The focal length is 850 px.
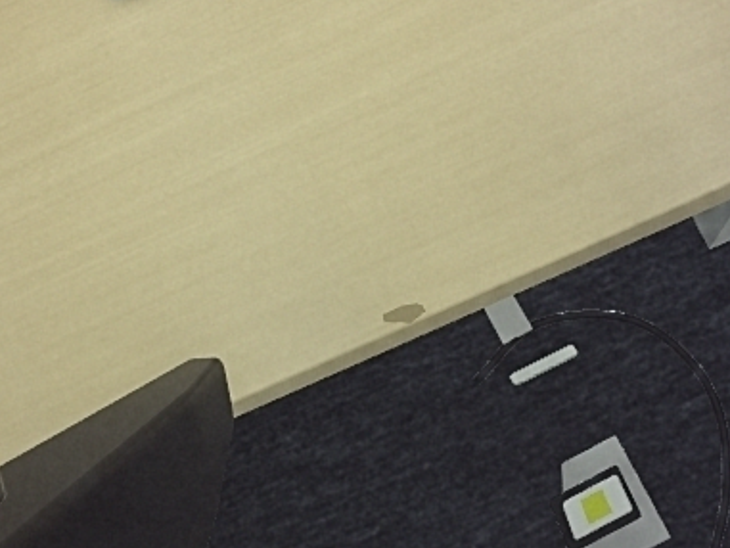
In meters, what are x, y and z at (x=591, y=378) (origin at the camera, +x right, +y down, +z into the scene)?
(0.235, 0.109, 0.860)

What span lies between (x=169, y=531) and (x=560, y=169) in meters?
0.12

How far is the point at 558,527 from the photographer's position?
2.751ft

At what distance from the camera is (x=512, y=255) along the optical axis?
0.18m

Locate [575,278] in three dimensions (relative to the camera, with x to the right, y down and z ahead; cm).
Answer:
(22.5, 0.5, 88.5)

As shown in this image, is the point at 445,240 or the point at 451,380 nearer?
the point at 445,240

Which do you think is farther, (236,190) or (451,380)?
(451,380)

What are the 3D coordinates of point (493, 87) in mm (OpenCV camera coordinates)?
(29, -43, 192)

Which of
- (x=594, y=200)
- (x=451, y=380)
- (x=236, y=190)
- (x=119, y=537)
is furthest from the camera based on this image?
(x=451, y=380)

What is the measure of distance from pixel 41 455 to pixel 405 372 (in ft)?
2.73

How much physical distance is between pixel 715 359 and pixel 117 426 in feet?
2.75

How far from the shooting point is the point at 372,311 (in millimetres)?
189

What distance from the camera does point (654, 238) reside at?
0.87 m

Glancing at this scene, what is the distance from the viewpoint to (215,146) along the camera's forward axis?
206 mm

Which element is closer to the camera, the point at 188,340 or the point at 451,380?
the point at 188,340

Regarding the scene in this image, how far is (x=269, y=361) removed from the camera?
0.19 m

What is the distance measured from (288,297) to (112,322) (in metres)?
0.04

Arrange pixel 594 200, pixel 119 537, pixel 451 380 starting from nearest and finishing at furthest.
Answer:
pixel 119 537
pixel 594 200
pixel 451 380

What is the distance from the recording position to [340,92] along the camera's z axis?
20.1 centimetres

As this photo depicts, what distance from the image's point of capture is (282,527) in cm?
90.8

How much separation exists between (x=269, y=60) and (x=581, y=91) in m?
0.07

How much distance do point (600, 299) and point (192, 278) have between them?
73.3 cm

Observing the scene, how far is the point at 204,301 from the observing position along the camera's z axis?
0.652 ft
